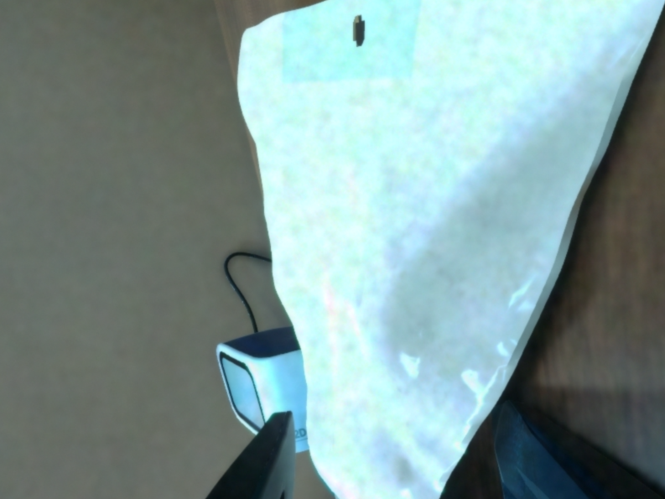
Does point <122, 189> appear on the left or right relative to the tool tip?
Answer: Left
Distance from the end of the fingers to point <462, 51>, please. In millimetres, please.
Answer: 81 millimetres
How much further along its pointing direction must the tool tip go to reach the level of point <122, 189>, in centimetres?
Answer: 33 centimetres
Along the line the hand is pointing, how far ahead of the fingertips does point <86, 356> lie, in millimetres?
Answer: 265 millimetres
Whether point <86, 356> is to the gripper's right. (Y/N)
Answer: N
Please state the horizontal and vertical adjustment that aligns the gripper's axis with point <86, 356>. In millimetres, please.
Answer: Left 296 millimetres, down 175 millimetres
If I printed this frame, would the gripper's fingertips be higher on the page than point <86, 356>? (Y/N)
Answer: N
